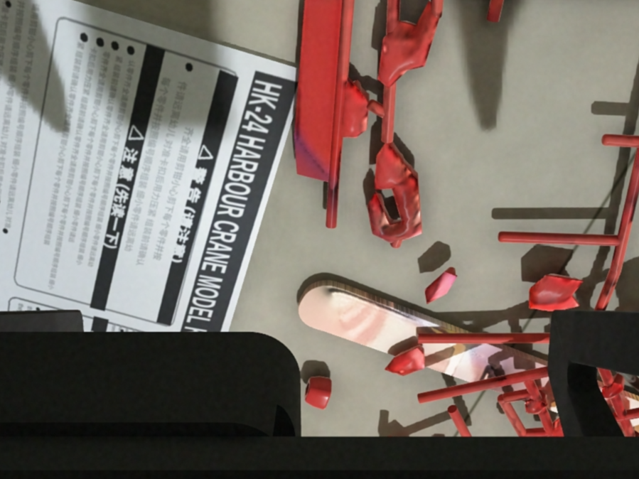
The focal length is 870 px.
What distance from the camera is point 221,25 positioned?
0.20 metres

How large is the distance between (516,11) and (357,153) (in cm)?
5.0

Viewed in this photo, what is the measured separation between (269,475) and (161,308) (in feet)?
0.53

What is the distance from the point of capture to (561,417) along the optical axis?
0.566 ft

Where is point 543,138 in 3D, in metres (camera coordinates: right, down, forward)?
(0.054, -0.025, 0.212)

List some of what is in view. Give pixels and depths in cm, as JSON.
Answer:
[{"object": "red parts runner", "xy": [315, 141], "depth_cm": 20.8}]

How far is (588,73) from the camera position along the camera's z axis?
0.667ft

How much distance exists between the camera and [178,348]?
101 mm

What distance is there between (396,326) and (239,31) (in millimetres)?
89

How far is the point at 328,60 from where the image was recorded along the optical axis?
198mm

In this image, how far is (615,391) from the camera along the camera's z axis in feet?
0.74

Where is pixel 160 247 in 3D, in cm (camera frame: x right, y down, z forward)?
(-4.1, 0.2, 22.7)

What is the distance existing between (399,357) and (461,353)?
1.8cm

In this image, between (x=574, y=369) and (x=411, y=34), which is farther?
(x=411, y=34)

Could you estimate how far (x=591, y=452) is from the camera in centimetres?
8.0

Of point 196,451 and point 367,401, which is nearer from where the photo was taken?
point 196,451

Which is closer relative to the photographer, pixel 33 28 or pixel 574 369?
pixel 574 369

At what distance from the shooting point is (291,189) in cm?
22.0
